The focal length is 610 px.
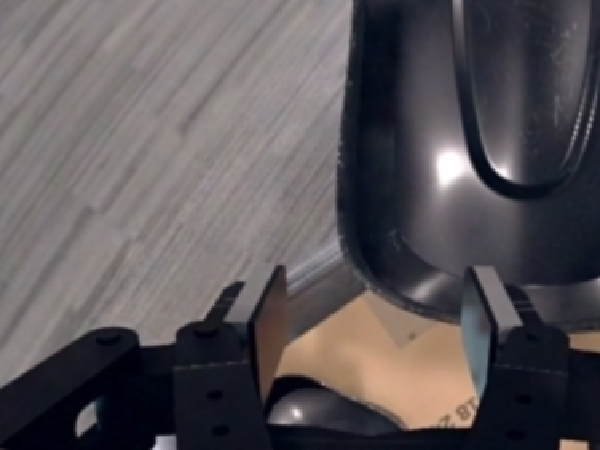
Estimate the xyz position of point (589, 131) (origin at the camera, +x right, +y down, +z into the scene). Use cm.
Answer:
(11.8, -3.7, 22.6)

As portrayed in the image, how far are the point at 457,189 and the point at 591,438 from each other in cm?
14.9

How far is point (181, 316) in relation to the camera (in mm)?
1119

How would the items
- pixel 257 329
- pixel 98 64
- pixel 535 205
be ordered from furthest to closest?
pixel 98 64 → pixel 535 205 → pixel 257 329

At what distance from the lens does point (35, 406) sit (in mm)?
89

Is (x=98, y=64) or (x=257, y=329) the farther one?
(x=98, y=64)

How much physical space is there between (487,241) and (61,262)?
1.12m

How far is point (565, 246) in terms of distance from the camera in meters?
0.23

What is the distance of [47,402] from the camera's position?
0.296ft

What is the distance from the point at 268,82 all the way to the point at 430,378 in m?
0.90

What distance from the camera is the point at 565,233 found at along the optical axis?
8.97 inches

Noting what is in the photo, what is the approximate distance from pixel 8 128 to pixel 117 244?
0.45m

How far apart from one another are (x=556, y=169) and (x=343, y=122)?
91mm

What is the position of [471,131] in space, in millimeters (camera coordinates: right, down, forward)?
(70, -38, 238)

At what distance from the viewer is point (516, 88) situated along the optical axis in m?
0.24

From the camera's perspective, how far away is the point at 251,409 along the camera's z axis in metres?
0.08

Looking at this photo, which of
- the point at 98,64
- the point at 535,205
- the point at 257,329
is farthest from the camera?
the point at 98,64

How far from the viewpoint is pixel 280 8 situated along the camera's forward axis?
50.62 inches

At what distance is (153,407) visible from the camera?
0.11m

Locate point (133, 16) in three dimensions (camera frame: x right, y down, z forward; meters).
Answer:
(-0.409, -0.484, 1.361)

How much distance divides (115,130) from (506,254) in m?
1.16
